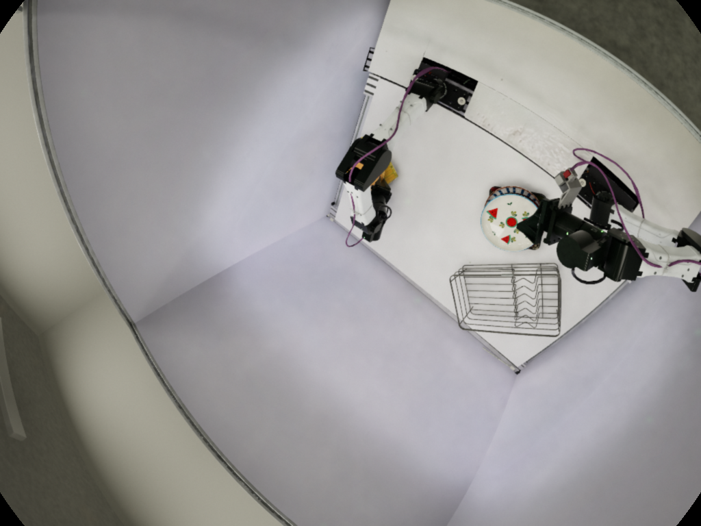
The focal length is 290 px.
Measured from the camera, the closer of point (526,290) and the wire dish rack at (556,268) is the wire dish rack at (556,268).
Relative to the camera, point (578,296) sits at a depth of 77.9 cm.
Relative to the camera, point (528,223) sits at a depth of 55.1 cm.
